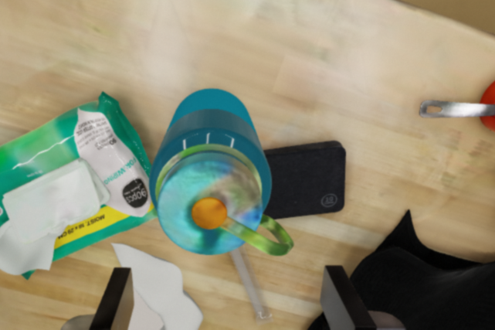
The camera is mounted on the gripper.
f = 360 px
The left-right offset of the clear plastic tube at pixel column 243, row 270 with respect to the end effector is 37 mm right.
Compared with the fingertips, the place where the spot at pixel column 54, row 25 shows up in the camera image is higher.
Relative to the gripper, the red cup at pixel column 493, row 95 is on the right.
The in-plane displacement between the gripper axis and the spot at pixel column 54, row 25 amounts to 175 mm left and 113 mm up.
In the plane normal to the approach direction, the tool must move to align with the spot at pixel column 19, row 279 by 275 mm left and 220 mm down.
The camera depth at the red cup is 393 mm.
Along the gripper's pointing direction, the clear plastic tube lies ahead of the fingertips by 256 mm.
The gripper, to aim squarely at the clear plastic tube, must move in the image down.
